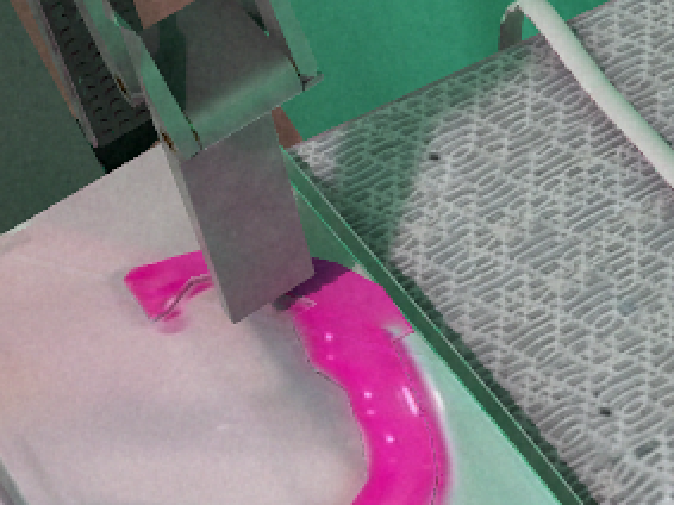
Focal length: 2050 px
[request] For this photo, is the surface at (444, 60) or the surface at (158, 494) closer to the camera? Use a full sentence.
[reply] Of the two, the surface at (444, 60) and the surface at (158, 494), the one nearest the camera is the surface at (158, 494).
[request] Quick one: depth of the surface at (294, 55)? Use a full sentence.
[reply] The distance from the camera to the surface at (294, 55) is 37.9 cm.
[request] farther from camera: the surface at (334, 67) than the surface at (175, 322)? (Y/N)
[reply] Y.
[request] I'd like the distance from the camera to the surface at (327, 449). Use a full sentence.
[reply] Looking through the camera, the surface at (327, 449) is about 46.7 cm away.
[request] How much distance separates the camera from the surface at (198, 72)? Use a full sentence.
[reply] The estimated depth of the surface at (198, 72) from the camera is 38.2 cm.
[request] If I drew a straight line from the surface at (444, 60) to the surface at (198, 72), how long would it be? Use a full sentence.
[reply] Taking depth into account, the surface at (444, 60) and the surface at (198, 72) are 68.1 cm apart.
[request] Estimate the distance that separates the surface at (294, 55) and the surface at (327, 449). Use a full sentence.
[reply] The surface at (294, 55) and the surface at (327, 449) are 11.9 cm apart.
